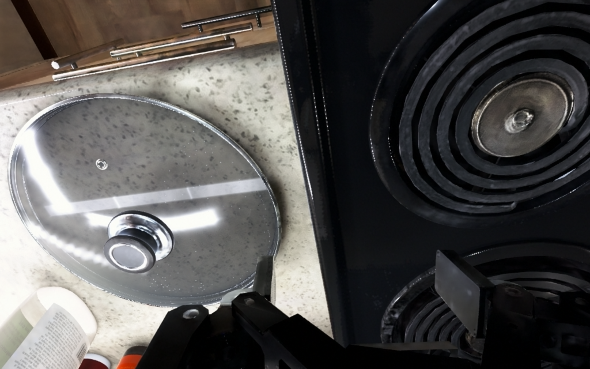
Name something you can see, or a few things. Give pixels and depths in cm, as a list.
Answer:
- glass lid (165, 244): 30.8 cm

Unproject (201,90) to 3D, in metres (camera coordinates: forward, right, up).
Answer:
(0.265, -0.076, 0.077)

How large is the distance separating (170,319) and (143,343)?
448 millimetres

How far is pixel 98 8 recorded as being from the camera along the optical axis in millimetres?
1018

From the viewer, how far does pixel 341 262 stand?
0.291 m

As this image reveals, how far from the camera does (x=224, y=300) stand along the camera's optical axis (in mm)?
121

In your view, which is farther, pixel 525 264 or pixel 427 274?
pixel 525 264

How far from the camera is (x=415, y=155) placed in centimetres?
25.7

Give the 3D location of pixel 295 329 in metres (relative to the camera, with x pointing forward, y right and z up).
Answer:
(0.088, 0.000, -0.039)

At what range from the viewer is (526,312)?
10.0 cm

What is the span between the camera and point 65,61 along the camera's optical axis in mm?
489

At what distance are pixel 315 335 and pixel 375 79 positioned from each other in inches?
6.61

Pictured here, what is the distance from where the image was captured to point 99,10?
1.022m

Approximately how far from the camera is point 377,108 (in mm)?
213

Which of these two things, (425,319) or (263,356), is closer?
(263,356)

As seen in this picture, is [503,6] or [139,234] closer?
[503,6]

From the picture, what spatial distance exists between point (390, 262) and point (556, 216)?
0.440 ft

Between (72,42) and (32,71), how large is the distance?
38.0cm
